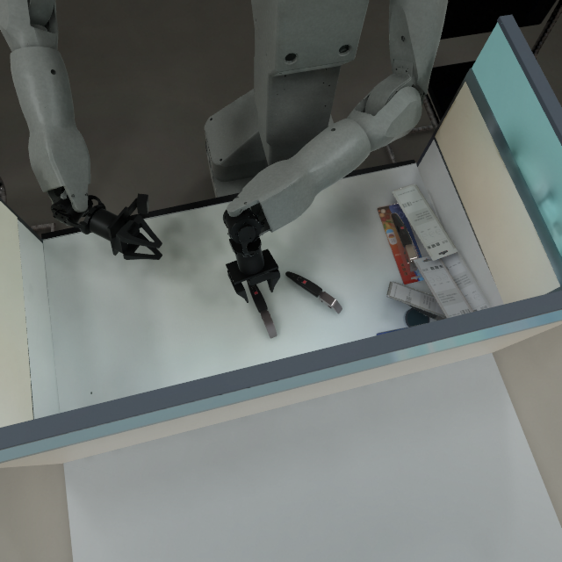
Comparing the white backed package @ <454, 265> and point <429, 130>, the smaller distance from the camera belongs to the white backed package @ <454, 265>.
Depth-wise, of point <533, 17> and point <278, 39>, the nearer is point <278, 39>.
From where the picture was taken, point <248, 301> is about 1.10 m away.
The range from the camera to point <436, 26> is 0.95 m.
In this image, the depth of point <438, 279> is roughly 1.14 m.
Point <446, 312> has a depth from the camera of 1.09 m.
